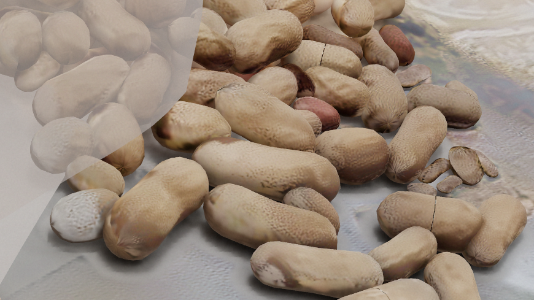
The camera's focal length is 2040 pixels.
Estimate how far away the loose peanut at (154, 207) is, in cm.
59.8
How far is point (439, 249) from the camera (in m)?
0.62
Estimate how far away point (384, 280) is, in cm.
59.4
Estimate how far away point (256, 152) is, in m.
0.62
